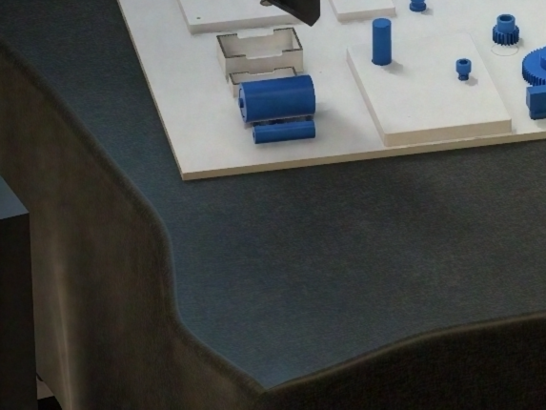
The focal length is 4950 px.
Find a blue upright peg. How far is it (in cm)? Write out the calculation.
Position in the image: (381, 53)
Opposite edges: (381, 18), (381, 65)
Size in the image = 65 - 18 = 47 px
Real size: about 4.0 cm
Depth = focal length * real size / size in the image = 4950 * 4.0 / 47 = 421.3 cm
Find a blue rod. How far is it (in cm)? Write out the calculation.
Position in the image: (262, 137)
Opposite edges: (252, 135), (315, 128)
Size in the image = sqrt((315 - 252)^2 + (135 - 128)^2) = 63 px
Real size: about 5.1 cm
Depth = focal length * real size / size in the image = 4950 * 5.1 / 63 = 400.7 cm
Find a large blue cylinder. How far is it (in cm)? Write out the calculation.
Position in the image: (290, 94)
Opposite edges: (238, 103), (315, 94)
Size in the image = sqrt((315 - 238)^2 + (103 - 94)^2) = 78 px
Real size: about 6.3 cm
Depth = focal length * real size / size in the image = 4950 * 6.3 / 78 = 399.8 cm
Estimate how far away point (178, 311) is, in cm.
379.9
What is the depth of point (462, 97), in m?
4.053
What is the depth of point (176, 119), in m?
4.040
